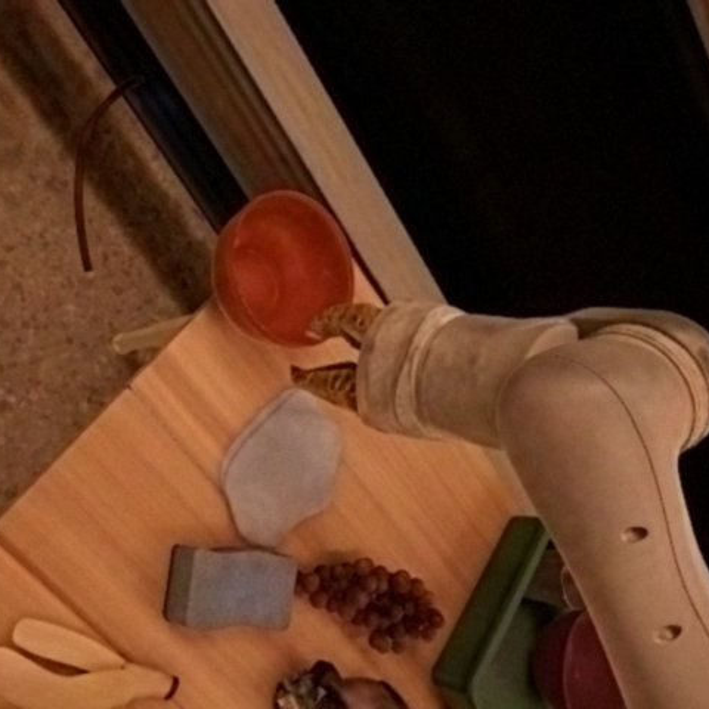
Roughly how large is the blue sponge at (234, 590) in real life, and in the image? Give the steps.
Physical span ~ 11.6 cm
Edge pixels: (167, 582), (293, 597)
Span in pixels = sqrt((293 - 167)**2 + (597 - 582)**2) = 127 px
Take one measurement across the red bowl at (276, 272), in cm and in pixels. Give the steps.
Physical span ~ 14.5 cm
Edge pixels: (282, 190), (282, 348)
Span in pixels = 348 - 190 = 158 px
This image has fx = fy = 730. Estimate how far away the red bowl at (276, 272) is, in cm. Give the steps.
Distance = focal length * physical span / span in pixels = 730 * 14.5 / 158 = 67.0 cm
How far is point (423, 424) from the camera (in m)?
0.467
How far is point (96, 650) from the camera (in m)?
0.569
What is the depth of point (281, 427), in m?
0.718
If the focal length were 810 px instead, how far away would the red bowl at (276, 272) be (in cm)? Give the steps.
Distance = focal length * physical span / span in pixels = 810 * 14.5 / 158 = 74.3 cm
